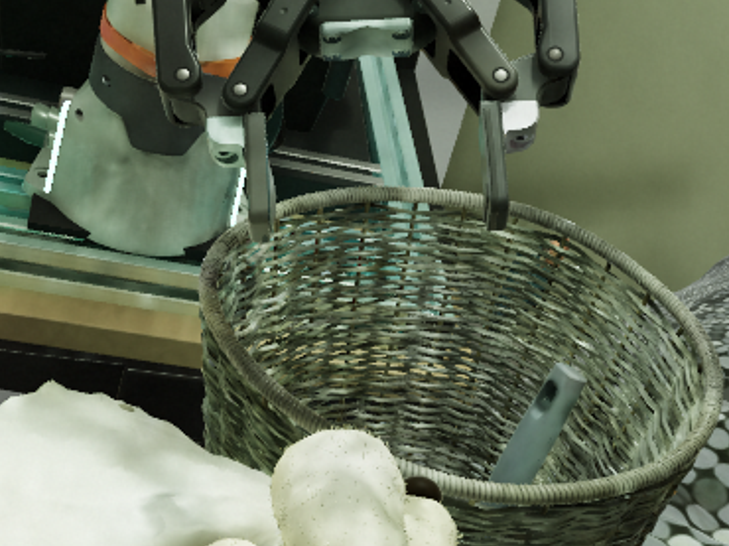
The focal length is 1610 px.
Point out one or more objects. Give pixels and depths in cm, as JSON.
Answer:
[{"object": "utensil handle", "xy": [525, 442], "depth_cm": 90.1}]

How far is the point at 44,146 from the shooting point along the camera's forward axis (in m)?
1.304

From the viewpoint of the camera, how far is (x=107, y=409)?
0.587 metres

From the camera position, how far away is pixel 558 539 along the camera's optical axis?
769 millimetres

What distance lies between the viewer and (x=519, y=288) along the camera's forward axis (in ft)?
3.222

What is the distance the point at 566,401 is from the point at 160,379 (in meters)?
0.449

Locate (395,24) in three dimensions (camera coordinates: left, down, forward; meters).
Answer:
(-0.010, -0.081, 0.525)

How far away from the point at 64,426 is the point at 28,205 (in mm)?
750

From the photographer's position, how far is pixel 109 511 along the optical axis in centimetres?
51.3

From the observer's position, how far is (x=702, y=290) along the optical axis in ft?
5.873

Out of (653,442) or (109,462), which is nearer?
(109,462)

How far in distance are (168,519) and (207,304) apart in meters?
0.312

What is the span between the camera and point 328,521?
0.447 meters

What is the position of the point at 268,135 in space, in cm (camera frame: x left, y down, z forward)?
(7.8, -11.3, 131.9)

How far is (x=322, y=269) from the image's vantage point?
0.957m

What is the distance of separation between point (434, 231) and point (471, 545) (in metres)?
0.261
